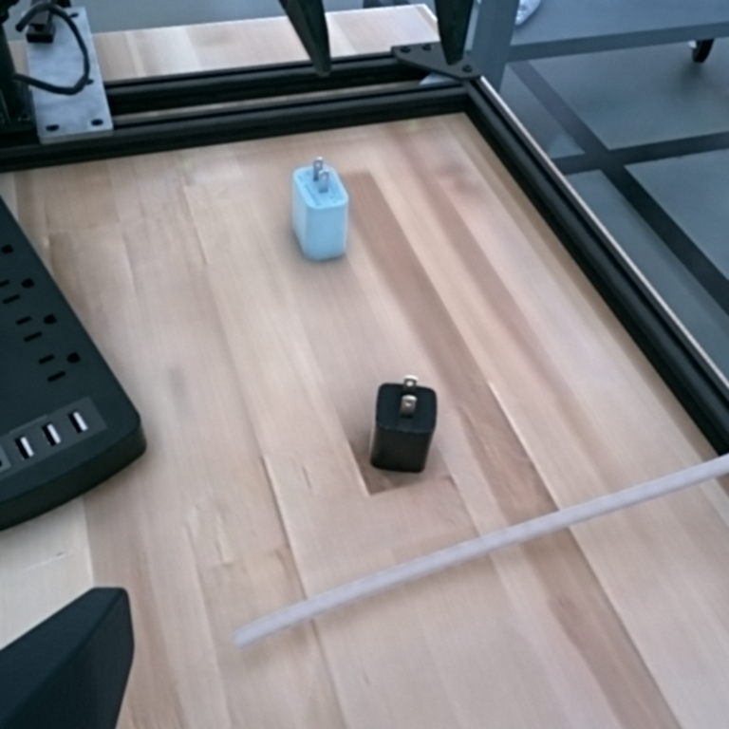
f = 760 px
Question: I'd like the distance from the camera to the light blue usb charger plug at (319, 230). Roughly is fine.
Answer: 0.48 metres

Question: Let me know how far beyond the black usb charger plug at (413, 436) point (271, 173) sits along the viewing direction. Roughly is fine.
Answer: 0.18 metres

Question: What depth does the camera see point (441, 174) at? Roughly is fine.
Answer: 0.58 metres

